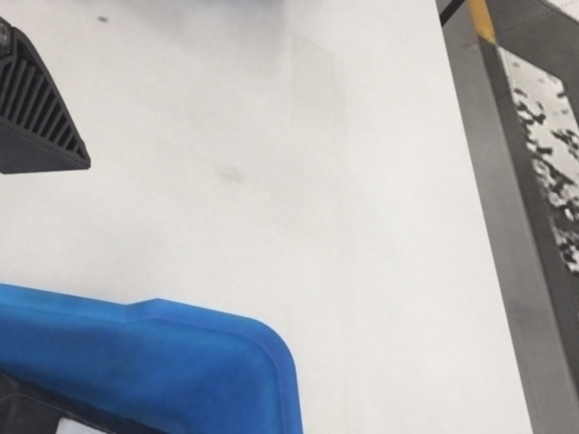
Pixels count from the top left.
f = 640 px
### The point at [390, 211] or the point at [191, 154]: which one is nearer the camera? Answer in a sentence.
Between the point at [390, 211] and the point at [191, 154], the lens is nearest to the point at [191, 154].

### How far does the point at [227, 346] lie from the point of view of this shot? Give it in mm. Answer in a sentence.
From where the picture was taken, the point at [227, 346] is about 314 mm away.

### distance from the point at [191, 154] to the point at [227, 346]? Give it in mm. Answer in a sentence.
The direct distance between the point at [191, 154] and the point at [227, 346] works out to 200 mm.

### Report the depth value at the point at [345, 117]. Give it in mm. Answer in a sentence.
Looking through the camera, the point at [345, 117] is about 603 mm away.

### How far apart are the point at [489, 271] and the point at [411, 55] in real space, point to point? Give it in mm. Answer in a sentence.
The 3D distance between the point at [489, 271] and the point at [411, 55] comes to 294 mm.

### how far between the point at [390, 211] and the point at [345, 117]
Give it in mm. Reply in plain English.
Straight-line distance, the point at [390, 211] to the point at [345, 117]: 108 mm.

